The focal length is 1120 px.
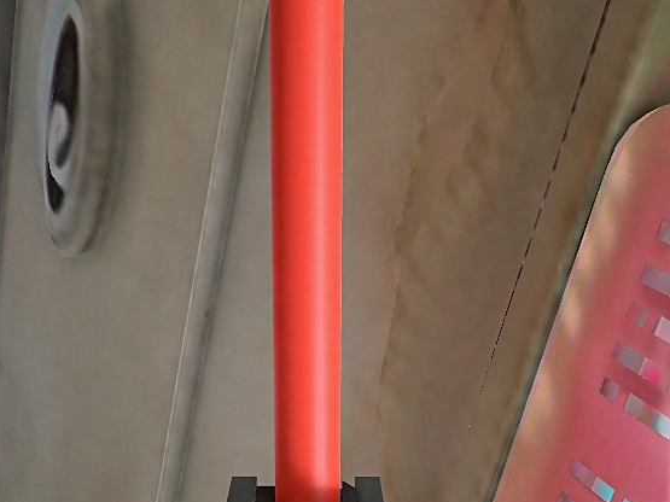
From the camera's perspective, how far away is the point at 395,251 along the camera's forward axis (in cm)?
35.0

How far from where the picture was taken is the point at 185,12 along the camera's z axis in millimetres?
410

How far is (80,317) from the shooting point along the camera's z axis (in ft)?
1.661

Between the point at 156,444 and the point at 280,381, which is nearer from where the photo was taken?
the point at 280,381

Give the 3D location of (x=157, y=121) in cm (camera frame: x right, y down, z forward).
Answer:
(-6.8, -5.0, 43.4)

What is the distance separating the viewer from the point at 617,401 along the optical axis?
0.796 ft

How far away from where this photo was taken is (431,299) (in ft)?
0.932

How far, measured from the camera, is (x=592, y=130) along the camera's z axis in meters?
0.246

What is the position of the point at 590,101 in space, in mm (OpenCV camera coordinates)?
(55, -32, 245)

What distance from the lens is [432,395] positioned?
0.288m

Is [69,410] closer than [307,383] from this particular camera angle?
No

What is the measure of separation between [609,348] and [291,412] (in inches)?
4.63

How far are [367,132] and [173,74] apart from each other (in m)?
0.101

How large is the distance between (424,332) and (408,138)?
0.248ft

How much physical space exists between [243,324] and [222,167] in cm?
5.9

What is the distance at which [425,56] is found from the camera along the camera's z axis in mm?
331

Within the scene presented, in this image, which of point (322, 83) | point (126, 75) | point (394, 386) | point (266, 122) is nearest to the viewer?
point (322, 83)
